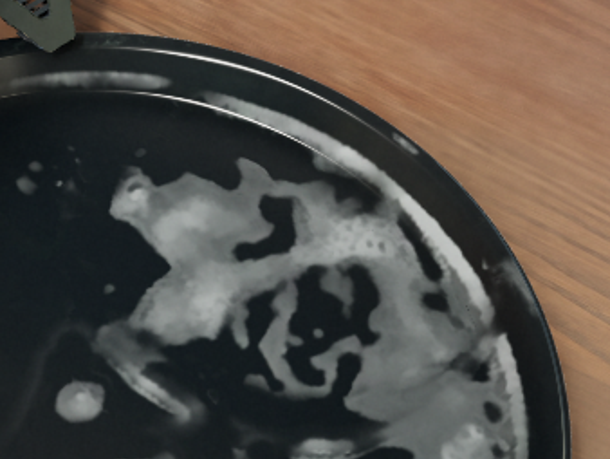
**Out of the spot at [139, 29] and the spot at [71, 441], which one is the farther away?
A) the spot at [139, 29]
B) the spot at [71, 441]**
A

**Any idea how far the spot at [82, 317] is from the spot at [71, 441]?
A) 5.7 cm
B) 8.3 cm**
A

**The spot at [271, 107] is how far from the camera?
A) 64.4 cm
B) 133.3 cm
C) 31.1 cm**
A

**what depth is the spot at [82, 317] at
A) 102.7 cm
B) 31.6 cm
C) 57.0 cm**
C

